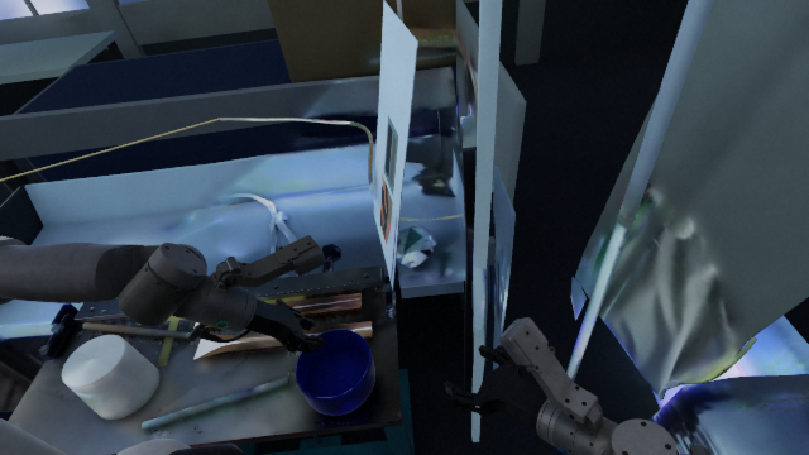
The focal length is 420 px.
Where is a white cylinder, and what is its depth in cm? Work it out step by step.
Location: (129, 376)
Edges: (79, 347), (142, 405)
Apparent size = sqrt((142 - 79)^2 + (405 - 347)^2) = 86 px
True size ≈ 13.6 cm
Depth = focal length * true size / apparent size = 420 * 13.6 / 86 = 66.4 cm
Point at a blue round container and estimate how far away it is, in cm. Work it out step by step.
Location: (331, 388)
Edges: (322, 332), (349, 411)
Apparent size = sqrt((349 - 322)^2 + (411 - 332)^2) = 83 px
True size ≈ 12.8 cm
Depth = focal length * true size / apparent size = 420 * 12.8 / 83 = 64.8 cm
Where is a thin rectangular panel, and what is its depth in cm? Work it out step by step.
Location: (389, 183)
Edges: (387, 270), (400, 20)
Apparent size = sqrt((400 - 387)^2 + (270 - 20)^2) = 250 px
True size ≈ 37.8 cm
Depth = focal length * true size / apparent size = 420 * 37.8 / 250 = 63.5 cm
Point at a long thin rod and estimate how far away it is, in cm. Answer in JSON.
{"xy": [167, 335], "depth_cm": 79.2}
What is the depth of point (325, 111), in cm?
124.8
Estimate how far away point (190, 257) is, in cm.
49.2
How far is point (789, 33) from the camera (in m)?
0.573
